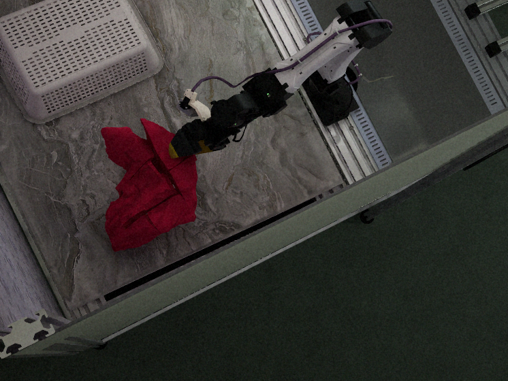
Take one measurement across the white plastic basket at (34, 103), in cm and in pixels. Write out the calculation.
Physical span: about 35.6 cm
Opposite edges: (2, 79), (143, 18)
Apparent span = sqrt((143 - 2)^2 + (79 - 18)^2) = 154 px
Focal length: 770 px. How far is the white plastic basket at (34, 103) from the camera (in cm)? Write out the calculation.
Distance = focal length * physical span / apparent span = 770 * 35.6 / 154 = 178.0 cm
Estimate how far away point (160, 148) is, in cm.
165.5
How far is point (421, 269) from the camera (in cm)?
278.2
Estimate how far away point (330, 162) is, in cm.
194.9
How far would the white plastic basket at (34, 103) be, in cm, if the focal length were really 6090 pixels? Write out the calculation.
Distance = focal length * physical span / apparent span = 6090 * 35.6 / 154 = 1407.8 cm
